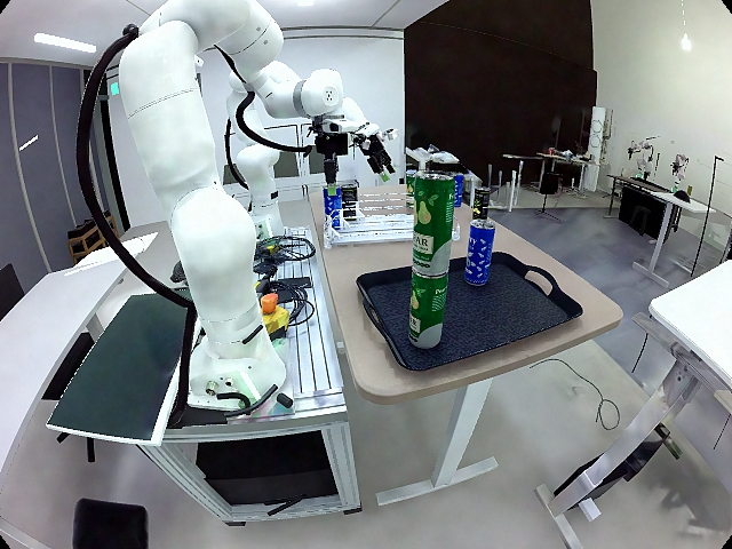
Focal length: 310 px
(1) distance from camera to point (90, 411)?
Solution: 40.8 cm
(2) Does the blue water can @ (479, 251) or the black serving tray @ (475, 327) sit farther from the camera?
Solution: The blue water can
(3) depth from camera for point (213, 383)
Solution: 49.6 cm
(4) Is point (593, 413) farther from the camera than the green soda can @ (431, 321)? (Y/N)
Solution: Y
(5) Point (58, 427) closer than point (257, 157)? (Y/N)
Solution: Y
